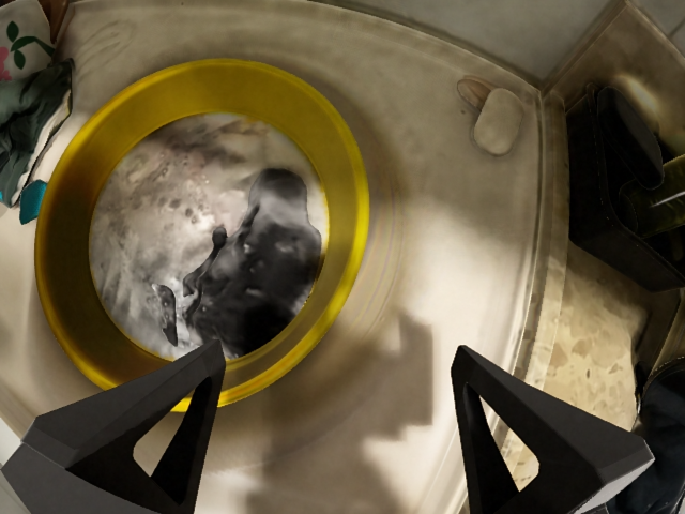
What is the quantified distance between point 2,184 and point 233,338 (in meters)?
0.37

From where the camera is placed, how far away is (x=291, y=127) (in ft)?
1.01

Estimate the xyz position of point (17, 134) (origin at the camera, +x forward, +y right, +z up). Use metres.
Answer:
(0.203, -0.391, 0.147)

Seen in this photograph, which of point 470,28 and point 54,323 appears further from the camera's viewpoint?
point 470,28

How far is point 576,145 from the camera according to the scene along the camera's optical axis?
204 millimetres

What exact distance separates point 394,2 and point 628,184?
27.8cm

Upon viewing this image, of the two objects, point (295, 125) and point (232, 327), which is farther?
point (295, 125)

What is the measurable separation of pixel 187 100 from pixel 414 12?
0.26 metres

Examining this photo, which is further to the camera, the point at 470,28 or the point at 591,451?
the point at 470,28

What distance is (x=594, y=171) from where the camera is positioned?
175 millimetres

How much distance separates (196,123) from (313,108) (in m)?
0.15

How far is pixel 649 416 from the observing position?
0.17 meters

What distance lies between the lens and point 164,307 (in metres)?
0.27

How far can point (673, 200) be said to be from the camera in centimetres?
15.6

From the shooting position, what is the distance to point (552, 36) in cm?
18.5

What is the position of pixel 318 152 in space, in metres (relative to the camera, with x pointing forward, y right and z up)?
(0.299, -0.024, 0.105)

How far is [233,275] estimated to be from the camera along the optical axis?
26.8cm

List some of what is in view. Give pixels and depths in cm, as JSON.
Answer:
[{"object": "black clothes", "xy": [278, 263], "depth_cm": 27.7}, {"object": "beige soap bar", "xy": [504, 133], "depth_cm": 22.6}]
